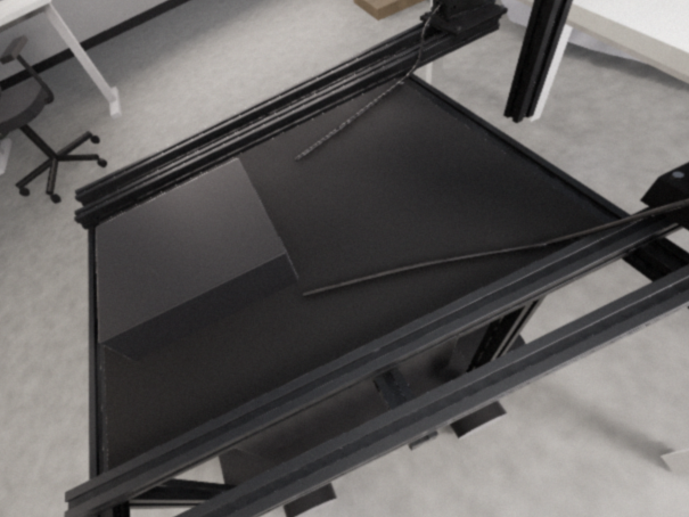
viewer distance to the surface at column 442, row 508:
870 mm
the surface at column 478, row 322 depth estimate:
404 mm
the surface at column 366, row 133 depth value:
644 mm
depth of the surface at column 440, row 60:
1316 mm
